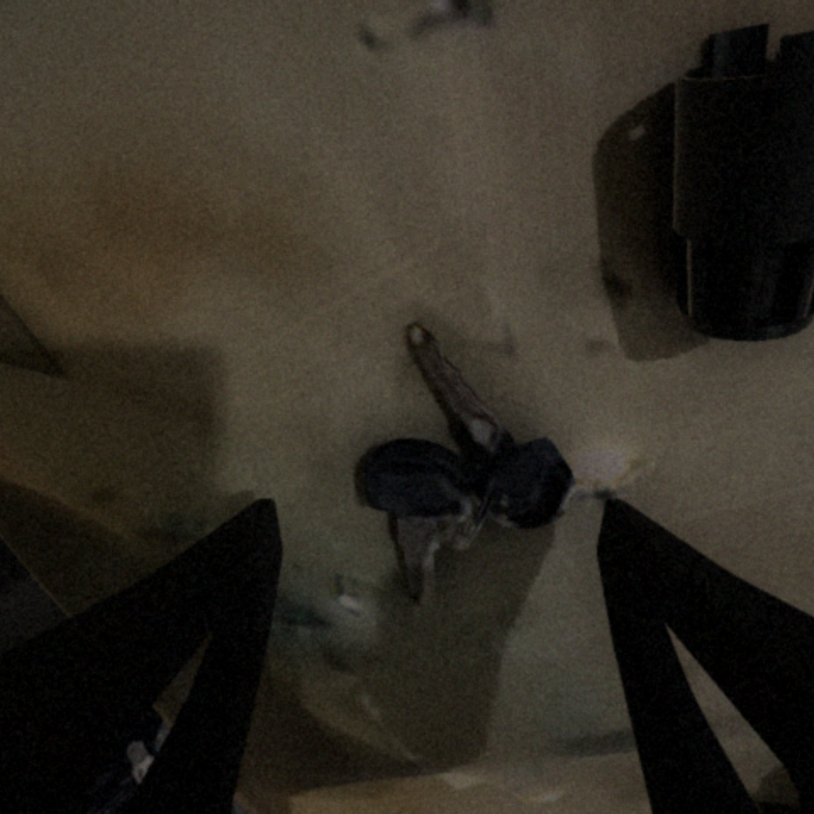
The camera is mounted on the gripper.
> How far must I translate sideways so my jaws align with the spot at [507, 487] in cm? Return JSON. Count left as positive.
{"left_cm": -1.4}
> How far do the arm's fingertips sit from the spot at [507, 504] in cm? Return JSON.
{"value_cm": 1.6}
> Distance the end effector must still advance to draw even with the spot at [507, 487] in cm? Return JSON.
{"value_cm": 0.7}
